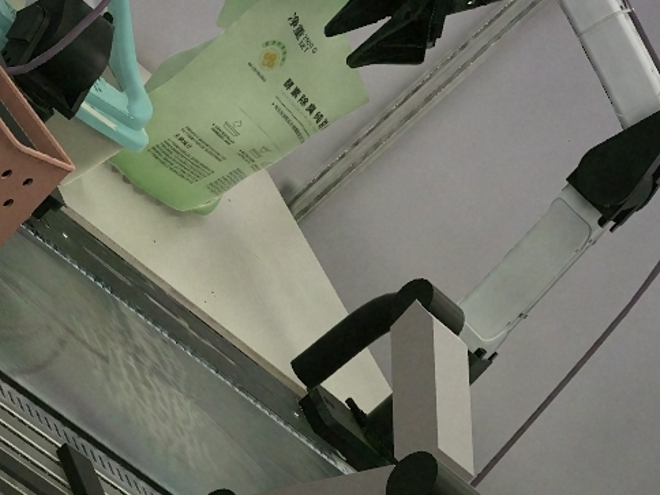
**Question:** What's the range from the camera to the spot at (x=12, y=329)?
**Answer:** About 2.56 m.

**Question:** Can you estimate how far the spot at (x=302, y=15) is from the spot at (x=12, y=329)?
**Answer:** Close to 0.83 m.

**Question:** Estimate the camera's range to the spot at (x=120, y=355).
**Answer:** Around 2.76 m.

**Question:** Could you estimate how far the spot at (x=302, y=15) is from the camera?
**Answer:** 3.29 m, roughly.

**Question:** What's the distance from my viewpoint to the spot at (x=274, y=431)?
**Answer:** The spot at (x=274, y=431) sits about 3.01 m away.

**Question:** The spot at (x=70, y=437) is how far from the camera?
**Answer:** 2.49 m.

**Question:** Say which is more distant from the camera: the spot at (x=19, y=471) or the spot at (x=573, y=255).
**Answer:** The spot at (x=573, y=255), by depth.

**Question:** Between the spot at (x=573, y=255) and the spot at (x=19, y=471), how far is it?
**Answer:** About 0.97 m apart.

